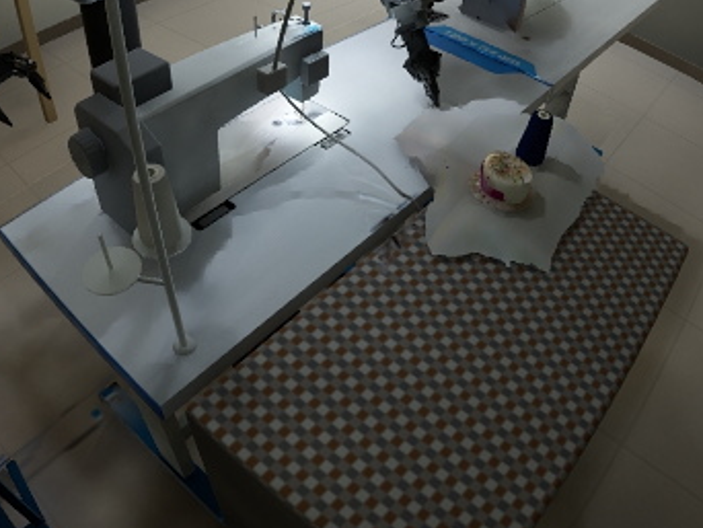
is the white fabric sheet at (453, 155) behind pixel (58, 181) depth-wise No.
Find which of the thread stand at (118, 268) and the cream hat-shaped pincushion at (508, 183) lies farther from the camera. cream hat-shaped pincushion
How far is pixel (255, 471) from where the picture was taken in cm? 72.9
Pixel (677, 442) closer than the handwheel at (87, 146)? No.
Estimate how far from the lens the sewing machine at (494, 3) is. I need it in cm. 156.6
What's the distance to pixel (268, 60) from the camera position in cm? 99.0
